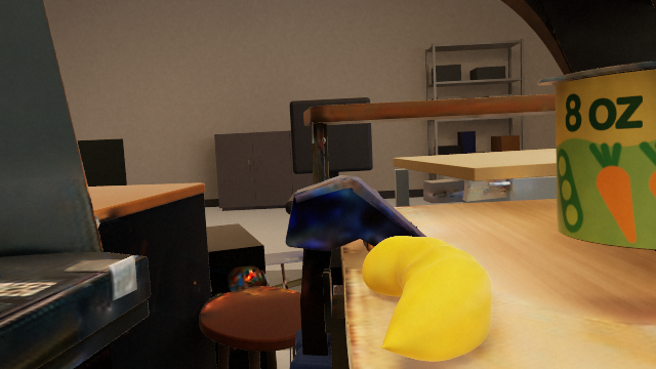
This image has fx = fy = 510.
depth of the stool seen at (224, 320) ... 104.4 cm
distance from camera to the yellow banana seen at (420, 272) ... 16.0 cm
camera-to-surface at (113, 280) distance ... 47.0 cm
